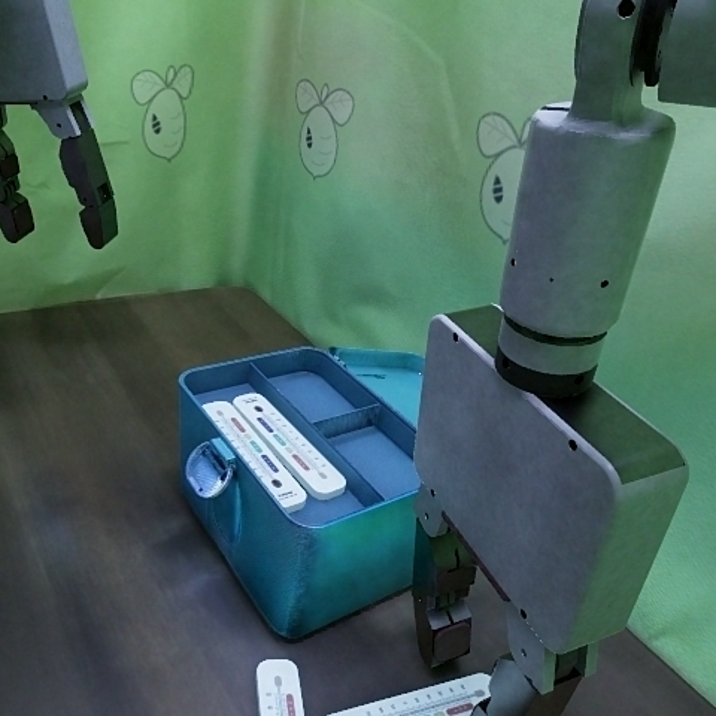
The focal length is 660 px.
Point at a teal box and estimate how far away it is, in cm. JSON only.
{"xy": [257, 539], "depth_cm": 51.0}
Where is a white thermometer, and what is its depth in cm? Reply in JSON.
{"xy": [266, 415], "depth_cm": 58.9}
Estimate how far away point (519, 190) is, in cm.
28.2
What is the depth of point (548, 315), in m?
0.286
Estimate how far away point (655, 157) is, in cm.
24.8
